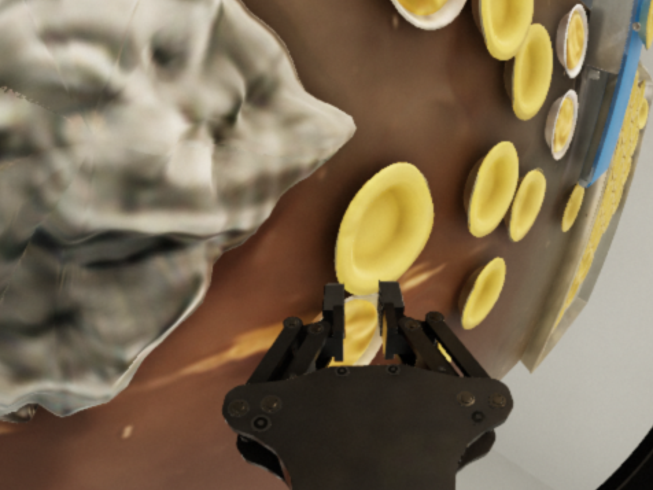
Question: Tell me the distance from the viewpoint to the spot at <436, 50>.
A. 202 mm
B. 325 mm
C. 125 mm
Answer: A

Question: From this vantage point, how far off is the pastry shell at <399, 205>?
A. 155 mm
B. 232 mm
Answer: B

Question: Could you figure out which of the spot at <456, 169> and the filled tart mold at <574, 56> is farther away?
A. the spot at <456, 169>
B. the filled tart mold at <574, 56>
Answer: B

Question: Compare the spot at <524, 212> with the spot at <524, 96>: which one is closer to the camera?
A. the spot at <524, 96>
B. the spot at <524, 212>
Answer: A

